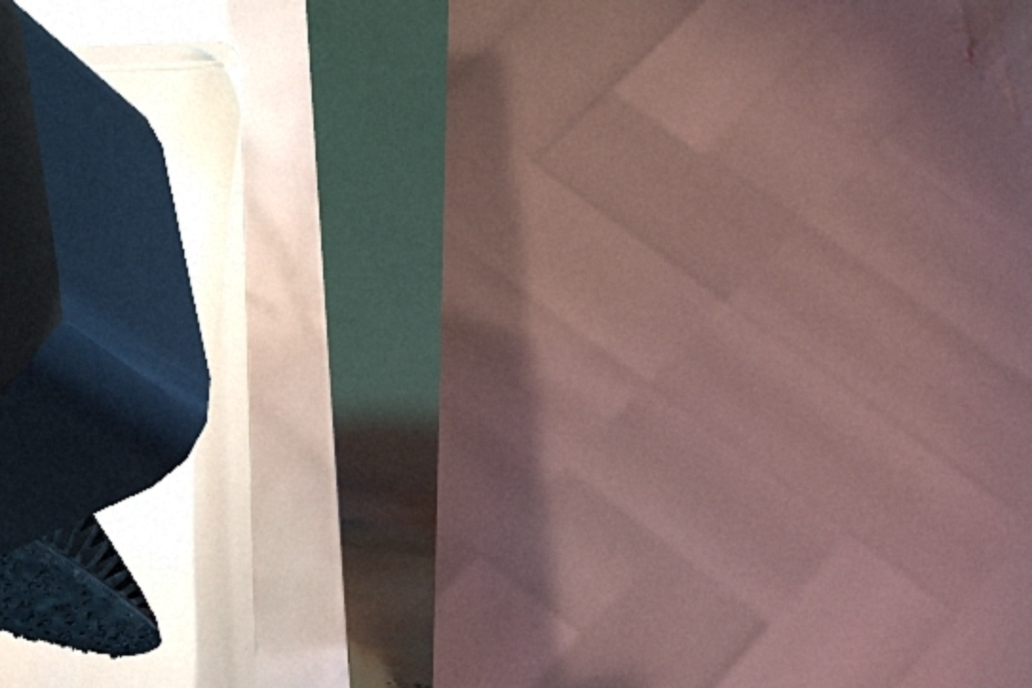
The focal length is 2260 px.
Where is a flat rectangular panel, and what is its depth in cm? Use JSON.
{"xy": [386, 113], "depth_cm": 56.0}
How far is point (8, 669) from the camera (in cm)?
135.3
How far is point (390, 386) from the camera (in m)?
0.682
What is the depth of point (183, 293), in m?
0.234
